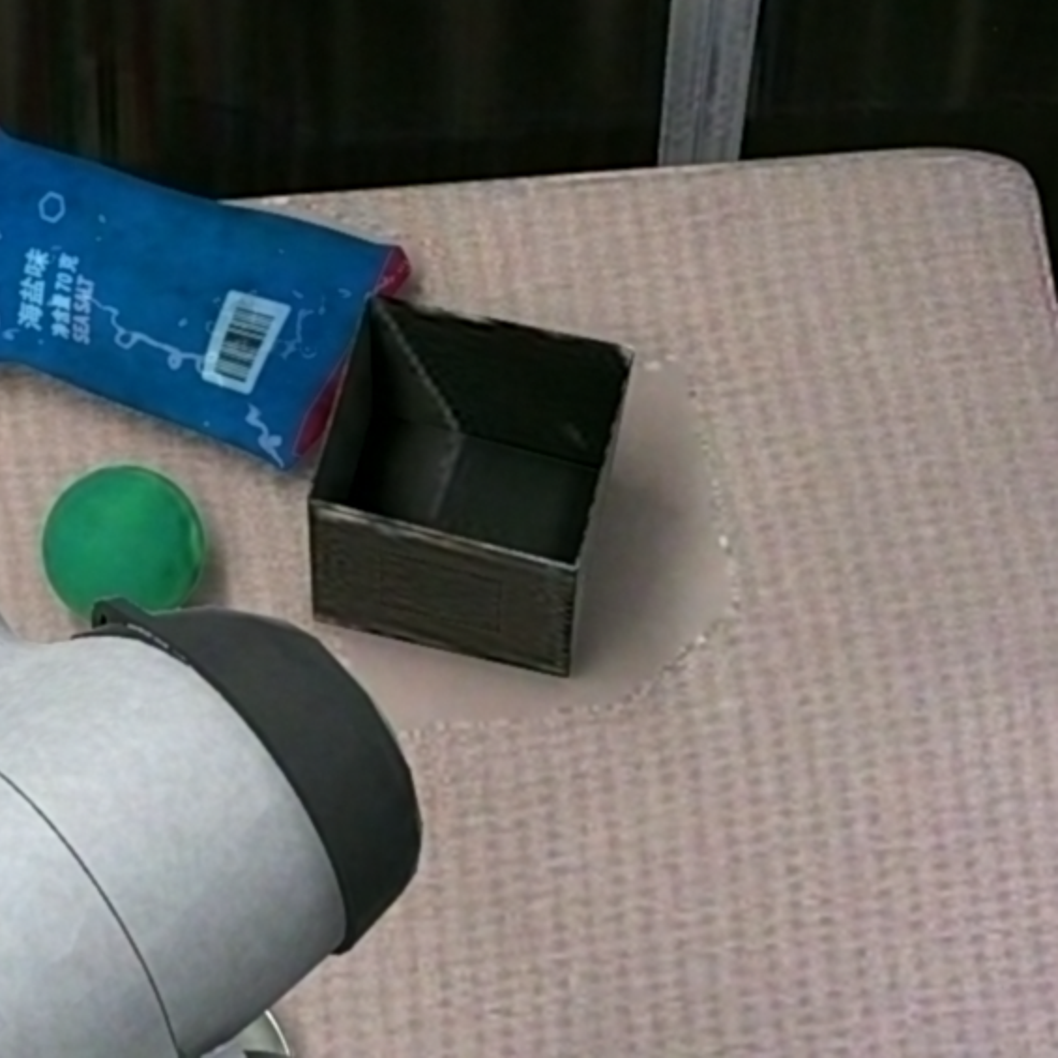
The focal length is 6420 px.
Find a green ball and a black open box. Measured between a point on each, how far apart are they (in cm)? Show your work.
Green ball: pixel (102, 558), depth ≈ 253.6 cm
Black open box: pixel (412, 446), depth ≈ 262.8 cm
Gap across the image ≈ 13.3 cm
Depth gap = 262.8 - 253.6 = 9.2 cm
Distance = √(gap across the image² + depth gap²) = √(13.3² + 9.2²) = 16.2 cm
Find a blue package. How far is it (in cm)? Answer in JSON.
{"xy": [143, 294], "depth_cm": 261.7}
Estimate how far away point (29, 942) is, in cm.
173.1
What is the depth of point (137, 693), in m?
1.777
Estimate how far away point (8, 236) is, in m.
2.641
